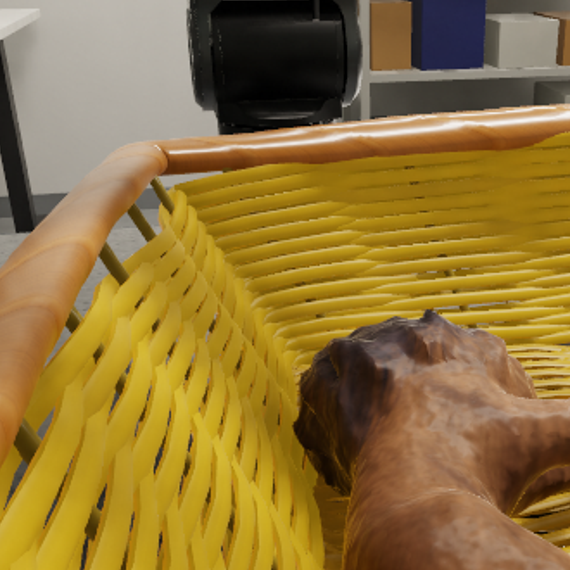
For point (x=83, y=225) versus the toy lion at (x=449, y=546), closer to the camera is the toy lion at (x=449, y=546).
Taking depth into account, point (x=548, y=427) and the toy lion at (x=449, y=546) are 3.5 cm apart.
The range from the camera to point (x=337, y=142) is 22.0 cm.
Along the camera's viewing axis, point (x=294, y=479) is 14.9 cm out.
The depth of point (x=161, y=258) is 17.2 cm.
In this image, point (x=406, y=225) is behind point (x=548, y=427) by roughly 9.9 cm.
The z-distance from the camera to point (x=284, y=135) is 22.1 cm.
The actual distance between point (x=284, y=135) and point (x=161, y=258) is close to 6.3 cm.
